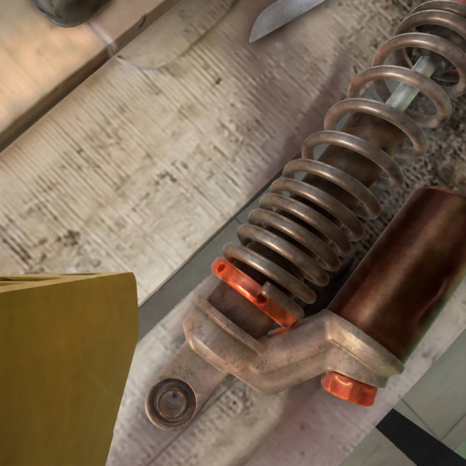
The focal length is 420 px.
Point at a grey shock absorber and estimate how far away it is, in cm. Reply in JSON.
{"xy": [329, 199], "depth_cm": 21.4}
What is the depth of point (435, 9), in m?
0.241
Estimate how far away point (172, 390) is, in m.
0.219
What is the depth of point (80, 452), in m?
0.058
